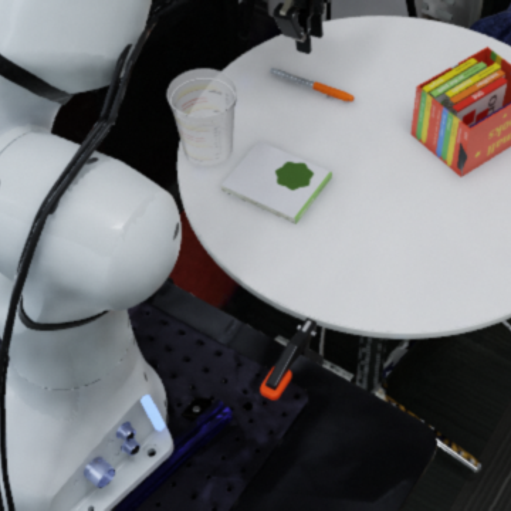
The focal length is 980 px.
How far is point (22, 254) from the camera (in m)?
0.675
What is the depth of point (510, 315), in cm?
122.8
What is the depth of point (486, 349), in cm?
206.0
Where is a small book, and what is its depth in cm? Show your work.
Position in the image: (270, 182)
Edge pixels: (238, 164), (315, 198)
Size in the image = sqrt((315 - 238)^2 + (198 - 164)^2) = 84 px
Physical size: about 12.1 cm
Distance from the camera = focal length * physical size / size in the image = 980 * 12.1 / 84 = 141.2 cm
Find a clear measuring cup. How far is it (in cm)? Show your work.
Position in the image: (215, 94)
Edge pixels: (201, 68), (201, 167)
Size in the image = 167 - 68 = 99 px
Physical size: about 13.4 cm
Distance from the camera = focal length * physical size / size in the image = 980 * 13.4 / 99 = 132.6 cm
